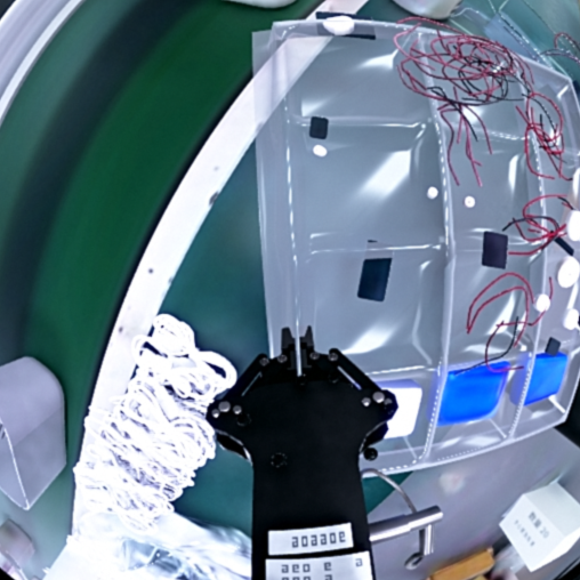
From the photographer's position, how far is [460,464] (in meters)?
1.103

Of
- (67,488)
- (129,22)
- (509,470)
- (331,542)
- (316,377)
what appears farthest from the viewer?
(509,470)

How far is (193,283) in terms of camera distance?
0.822ft

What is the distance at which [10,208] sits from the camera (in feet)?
0.790

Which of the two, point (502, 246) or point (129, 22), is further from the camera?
point (129, 22)

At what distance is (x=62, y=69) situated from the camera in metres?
0.214

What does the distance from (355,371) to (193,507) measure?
0.337 metres

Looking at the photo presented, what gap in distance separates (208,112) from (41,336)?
1.095 feet

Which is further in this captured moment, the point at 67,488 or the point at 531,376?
the point at 67,488

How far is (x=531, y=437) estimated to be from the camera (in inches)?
43.06

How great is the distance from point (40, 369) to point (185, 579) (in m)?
0.423

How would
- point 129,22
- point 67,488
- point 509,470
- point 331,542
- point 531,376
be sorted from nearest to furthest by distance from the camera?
point 331,542 < point 531,376 < point 129,22 < point 67,488 < point 509,470

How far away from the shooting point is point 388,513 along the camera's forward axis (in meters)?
1.148

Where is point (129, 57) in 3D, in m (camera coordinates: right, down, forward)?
(-0.188, -0.273, 0.217)

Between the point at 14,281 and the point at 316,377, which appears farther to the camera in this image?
the point at 14,281

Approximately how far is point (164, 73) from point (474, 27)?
39.3 cm

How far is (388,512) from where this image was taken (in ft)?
3.760

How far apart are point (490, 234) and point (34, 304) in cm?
47.7

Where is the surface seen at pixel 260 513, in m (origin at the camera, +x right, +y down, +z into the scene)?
(-0.011, 0.082, 0.082)

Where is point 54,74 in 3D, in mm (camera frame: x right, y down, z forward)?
(-328, -300, 215)

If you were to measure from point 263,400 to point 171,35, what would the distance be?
375 mm

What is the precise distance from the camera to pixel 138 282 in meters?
0.250

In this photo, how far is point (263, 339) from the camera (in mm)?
257
